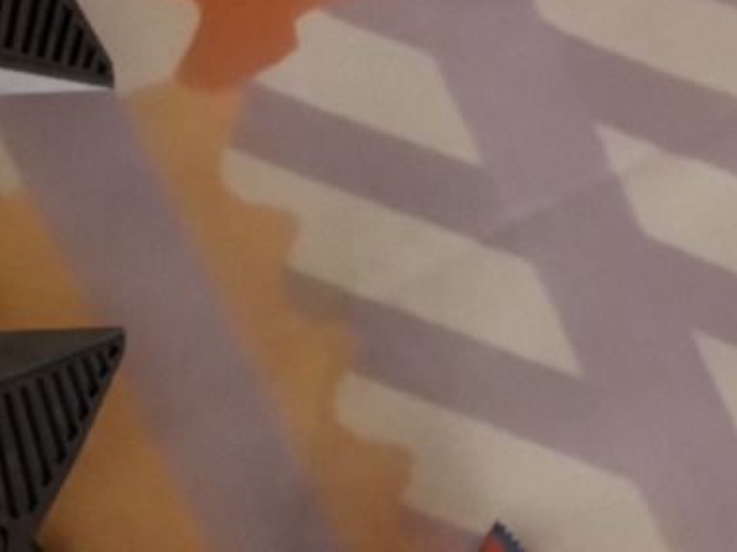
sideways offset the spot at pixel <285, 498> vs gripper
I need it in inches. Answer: Right by 1.1in
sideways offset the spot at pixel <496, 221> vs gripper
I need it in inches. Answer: Right by 2.8in
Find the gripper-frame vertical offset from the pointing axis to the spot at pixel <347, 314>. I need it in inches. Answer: Down by 1.0in
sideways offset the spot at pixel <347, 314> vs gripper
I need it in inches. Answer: Right by 1.6in
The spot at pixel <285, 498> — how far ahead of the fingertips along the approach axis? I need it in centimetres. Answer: 5.5cm
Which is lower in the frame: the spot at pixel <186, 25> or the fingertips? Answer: The fingertips
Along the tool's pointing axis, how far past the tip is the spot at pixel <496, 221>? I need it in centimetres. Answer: 5.9cm
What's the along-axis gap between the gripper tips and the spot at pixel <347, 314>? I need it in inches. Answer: 2.2in
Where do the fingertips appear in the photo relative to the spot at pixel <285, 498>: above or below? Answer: Above
